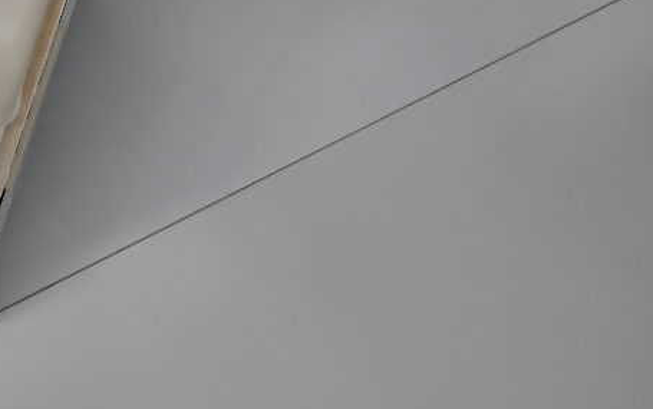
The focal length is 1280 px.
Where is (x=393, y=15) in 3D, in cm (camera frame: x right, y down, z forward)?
(4.9, -13.9, 94.5)

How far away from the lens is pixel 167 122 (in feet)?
2.950

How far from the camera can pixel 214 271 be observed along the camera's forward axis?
90.1 centimetres

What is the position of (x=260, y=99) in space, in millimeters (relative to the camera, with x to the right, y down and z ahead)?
(-47, -75, 916)

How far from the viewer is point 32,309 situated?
86.9 cm

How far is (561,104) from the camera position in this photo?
0.972 metres

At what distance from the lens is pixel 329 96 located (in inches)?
36.57

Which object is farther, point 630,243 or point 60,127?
point 630,243

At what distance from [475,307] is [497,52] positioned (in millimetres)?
190

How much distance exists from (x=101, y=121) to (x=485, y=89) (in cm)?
28.5

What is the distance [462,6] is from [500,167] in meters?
0.122

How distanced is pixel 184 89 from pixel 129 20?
6.2 cm

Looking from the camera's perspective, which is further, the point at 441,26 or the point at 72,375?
the point at 441,26

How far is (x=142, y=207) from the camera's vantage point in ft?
2.924

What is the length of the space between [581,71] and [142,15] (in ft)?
1.090

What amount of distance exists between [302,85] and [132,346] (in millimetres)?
222

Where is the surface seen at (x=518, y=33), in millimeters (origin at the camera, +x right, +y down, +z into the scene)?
(143, -127, 967)

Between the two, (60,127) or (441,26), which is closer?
(60,127)

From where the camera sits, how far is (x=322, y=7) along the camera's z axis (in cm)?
93.2

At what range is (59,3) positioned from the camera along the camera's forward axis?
45.8 centimetres

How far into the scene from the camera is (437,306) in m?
0.939
